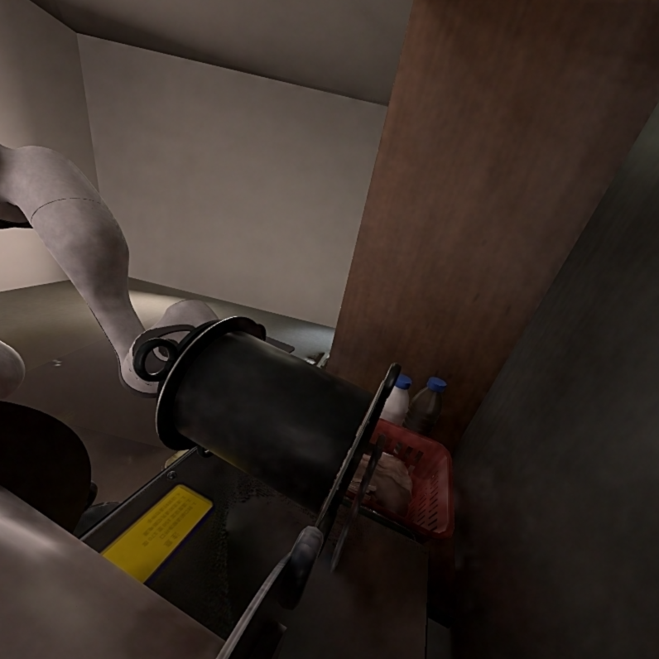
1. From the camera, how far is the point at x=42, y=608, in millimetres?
Around 60 mm.
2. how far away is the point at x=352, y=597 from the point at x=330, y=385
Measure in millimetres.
Around 161 mm.
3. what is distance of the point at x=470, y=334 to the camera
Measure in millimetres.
Around 475 mm.
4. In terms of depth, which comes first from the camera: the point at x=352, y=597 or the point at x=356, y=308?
The point at x=352, y=597.
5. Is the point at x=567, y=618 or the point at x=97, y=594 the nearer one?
The point at x=97, y=594.
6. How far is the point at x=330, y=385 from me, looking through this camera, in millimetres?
Around 198 mm.
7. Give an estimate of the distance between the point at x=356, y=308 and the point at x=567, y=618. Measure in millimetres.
Around 456 mm.
